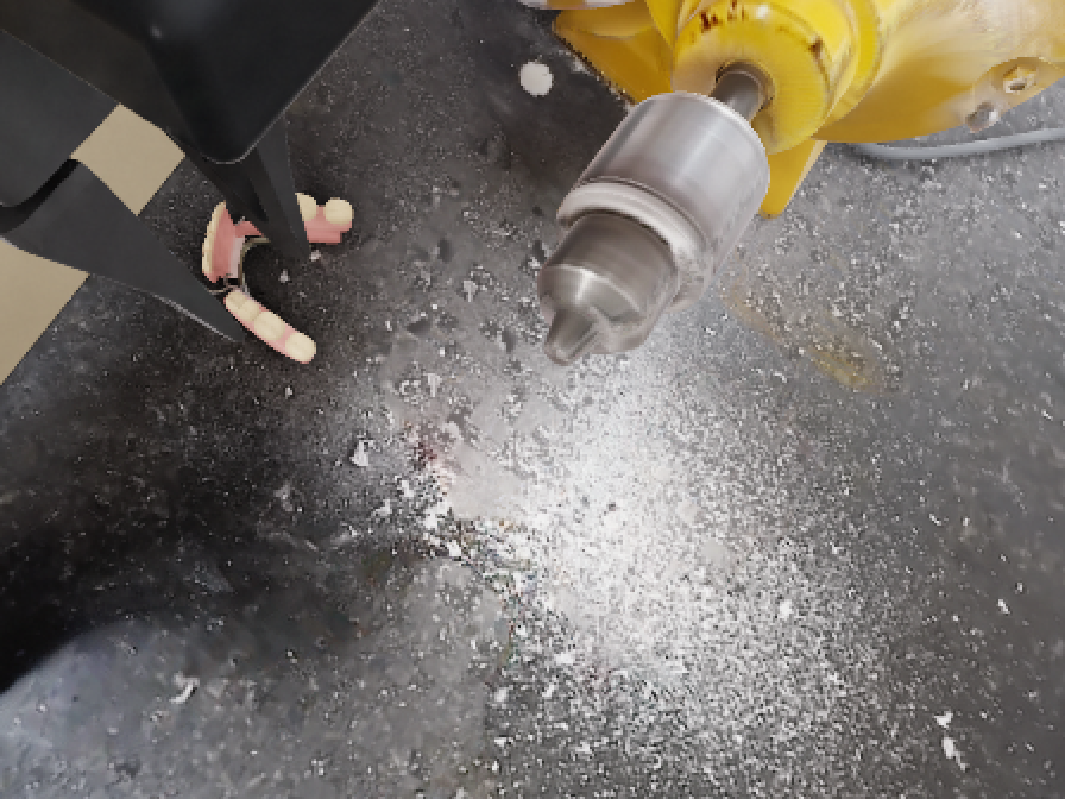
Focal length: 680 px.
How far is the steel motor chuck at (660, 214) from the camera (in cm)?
15.2
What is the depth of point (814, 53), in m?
0.156
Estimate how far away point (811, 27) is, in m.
0.152
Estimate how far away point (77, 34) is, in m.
0.072
